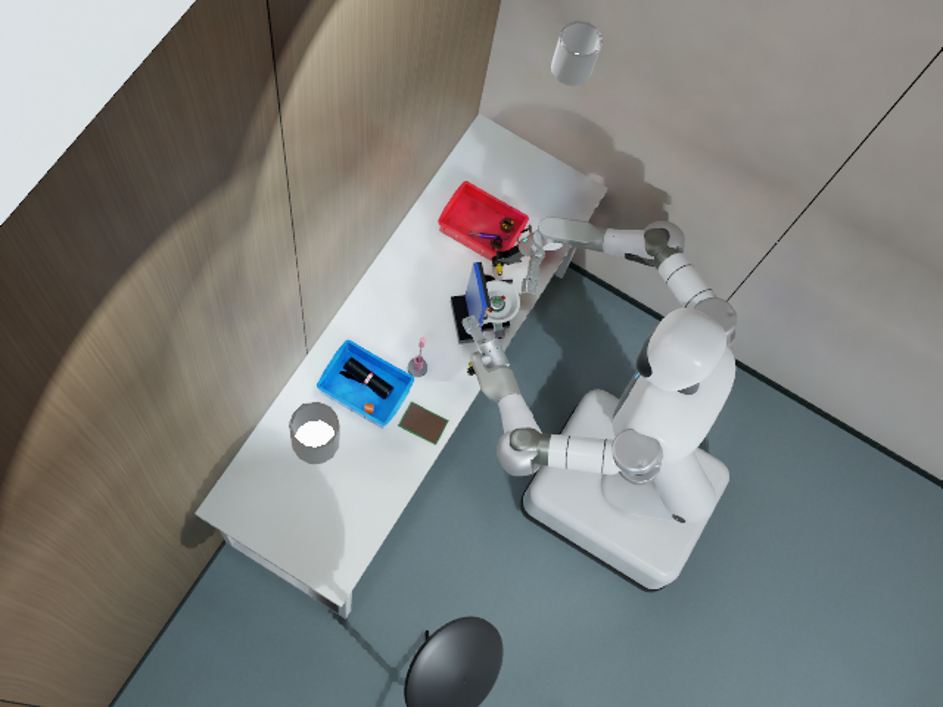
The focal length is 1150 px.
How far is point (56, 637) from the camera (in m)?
2.739
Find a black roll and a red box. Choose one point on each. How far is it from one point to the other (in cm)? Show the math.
Black roll: pixel (382, 391), depth ~ 343.5 cm
Red box: pixel (464, 205), depth ~ 371.7 cm
Difference across the image ~ 64.0 cm
Depth difference = 371.7 - 343.5 = 28.2 cm
Straight-line distance = sqrt(difference across the image**2 + depth difference**2) = sqrt(64.0**2 + 28.2**2) = 69.9 cm
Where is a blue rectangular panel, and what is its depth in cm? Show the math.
Position in the image: (478, 290)
Opposite edges: (459, 296), (508, 328)
Apparent span = sqrt((508 - 459)**2 + (328 - 296)**2) = 59 px
Actual span ~ 18.3 cm
Distance = focal length * actual span / apparent span = 1150 * 18.3 / 59 = 356.7 cm
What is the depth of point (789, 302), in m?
3.782
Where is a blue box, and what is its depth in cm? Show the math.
Position in the image: (336, 383)
Opposite edges: (328, 363), (401, 405)
Apparent span = sqrt((401 - 328)**2 + (405 - 363)**2) = 84 px
Actual span ~ 25.1 cm
Distance = focal length * actual span / apparent span = 1150 * 25.1 / 84 = 343.6 cm
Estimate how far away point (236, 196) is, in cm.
222.6
